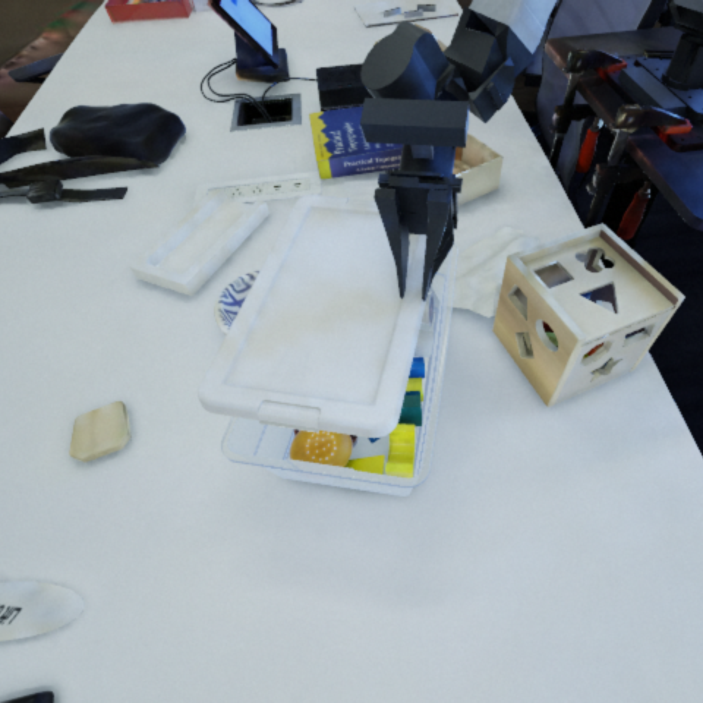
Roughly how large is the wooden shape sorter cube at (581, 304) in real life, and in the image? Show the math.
True span ≈ 19.4 cm
Endpoints: (510, 355), (644, 260)
Apparent span = sqrt((644 - 510)^2 + (355 - 260)^2) = 164 px
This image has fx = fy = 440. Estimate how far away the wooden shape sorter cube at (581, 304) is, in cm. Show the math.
Distance from the camera = focal length * true span / apparent span = 440 * 19.4 / 164 = 52.0 cm
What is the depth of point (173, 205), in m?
0.830
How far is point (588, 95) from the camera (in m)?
0.749
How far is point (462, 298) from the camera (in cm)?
65.3
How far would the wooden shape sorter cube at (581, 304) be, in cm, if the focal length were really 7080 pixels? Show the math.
Distance from the camera = focal length * true span / apparent span = 7080 * 19.4 / 164 = 837.5 cm
